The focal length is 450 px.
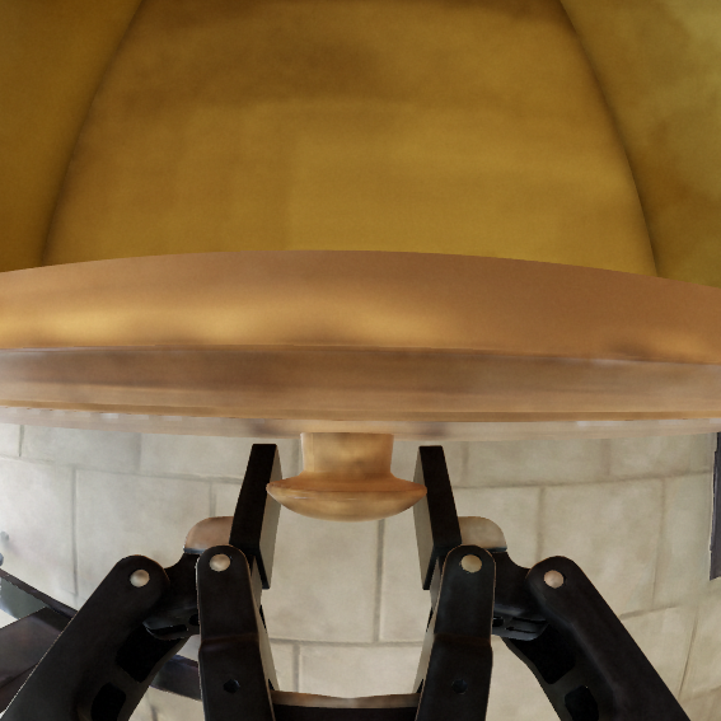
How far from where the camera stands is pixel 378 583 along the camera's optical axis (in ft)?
2.429

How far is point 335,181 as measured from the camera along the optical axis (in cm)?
19.7

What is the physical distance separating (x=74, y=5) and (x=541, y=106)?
0.275m

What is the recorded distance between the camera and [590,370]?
0.050 m

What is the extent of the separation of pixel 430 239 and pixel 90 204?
17.2 cm

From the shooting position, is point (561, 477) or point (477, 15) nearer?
point (477, 15)

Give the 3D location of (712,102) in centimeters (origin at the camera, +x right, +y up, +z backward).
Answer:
(15.7, 11.7, -13.2)

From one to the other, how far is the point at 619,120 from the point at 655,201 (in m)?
0.063

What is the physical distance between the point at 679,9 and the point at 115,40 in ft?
1.089

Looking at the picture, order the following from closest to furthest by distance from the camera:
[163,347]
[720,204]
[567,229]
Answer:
[163,347], [720,204], [567,229]

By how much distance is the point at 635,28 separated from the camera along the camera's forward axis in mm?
171

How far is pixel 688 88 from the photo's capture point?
14.5 cm

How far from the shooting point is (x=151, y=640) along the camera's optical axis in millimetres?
87

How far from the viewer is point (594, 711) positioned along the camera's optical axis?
0.070 m

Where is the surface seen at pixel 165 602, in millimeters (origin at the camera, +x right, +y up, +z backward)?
(-42, -53, -81)

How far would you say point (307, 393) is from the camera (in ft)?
0.193

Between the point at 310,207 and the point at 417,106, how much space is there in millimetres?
85

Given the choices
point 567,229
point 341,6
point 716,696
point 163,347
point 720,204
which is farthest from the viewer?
point 716,696

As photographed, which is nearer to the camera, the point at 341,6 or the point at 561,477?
the point at 341,6

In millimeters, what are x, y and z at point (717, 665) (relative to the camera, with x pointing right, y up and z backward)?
(944, -766, -696)

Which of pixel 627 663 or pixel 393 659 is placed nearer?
pixel 627 663

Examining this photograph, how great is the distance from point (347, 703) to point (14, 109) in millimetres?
255

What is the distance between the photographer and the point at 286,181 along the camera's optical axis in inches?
7.72
